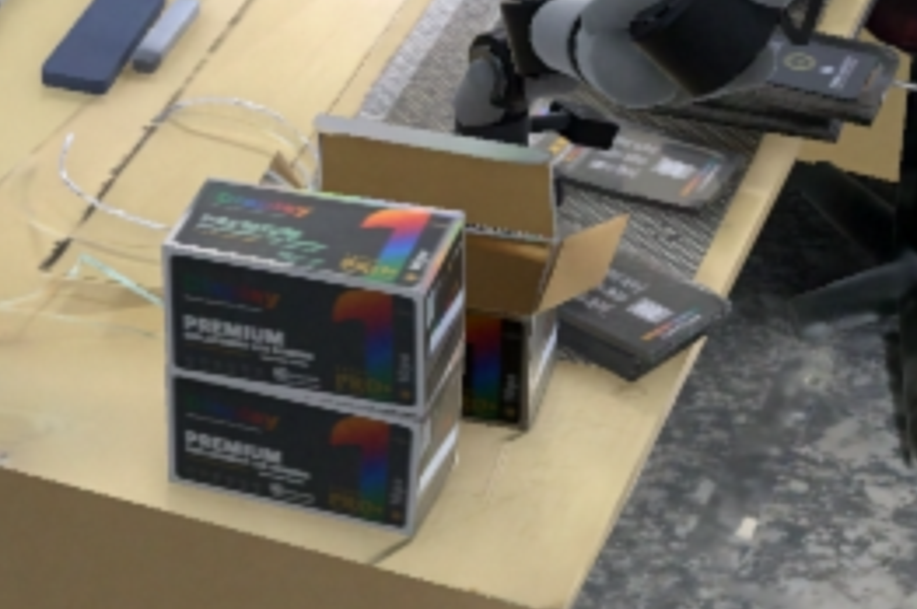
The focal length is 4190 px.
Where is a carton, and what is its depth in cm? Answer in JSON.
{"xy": [386, 288], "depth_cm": 284.9}
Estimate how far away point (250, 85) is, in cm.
345.0
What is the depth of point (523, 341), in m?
3.016
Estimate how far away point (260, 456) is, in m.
2.966
